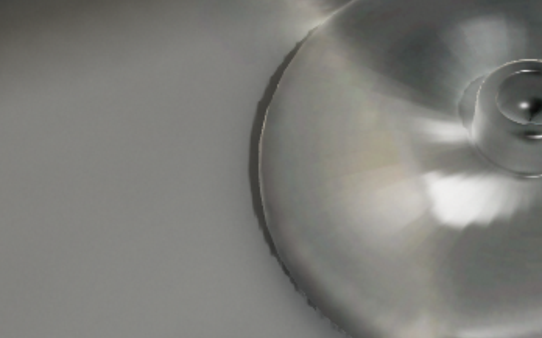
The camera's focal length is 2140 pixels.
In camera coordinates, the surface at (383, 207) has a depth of 0.551 m.
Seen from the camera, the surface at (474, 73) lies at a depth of 0.577 m.
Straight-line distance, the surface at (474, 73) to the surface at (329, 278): 0.076 m.
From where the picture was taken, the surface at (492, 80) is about 0.556 m away.
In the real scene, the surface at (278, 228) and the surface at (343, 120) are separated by 0.037 m, point to point.
